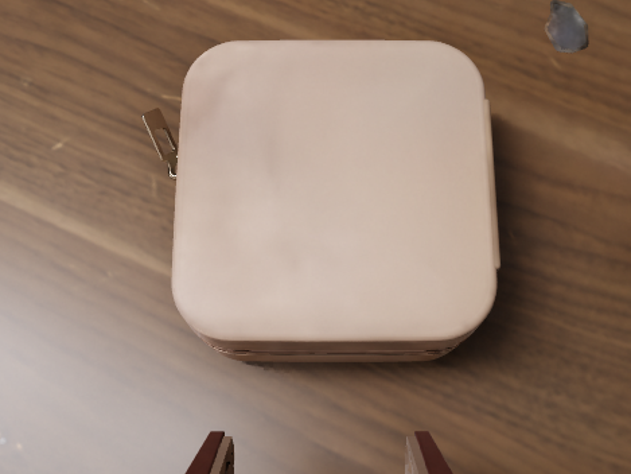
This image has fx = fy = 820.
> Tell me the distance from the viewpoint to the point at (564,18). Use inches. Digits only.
12.8
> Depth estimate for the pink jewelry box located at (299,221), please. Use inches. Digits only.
9.7
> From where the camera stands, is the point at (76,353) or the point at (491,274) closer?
point at (491,274)
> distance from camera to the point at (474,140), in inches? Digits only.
10.1
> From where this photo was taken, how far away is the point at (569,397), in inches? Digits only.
11.1
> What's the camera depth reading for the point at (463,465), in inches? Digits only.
10.9
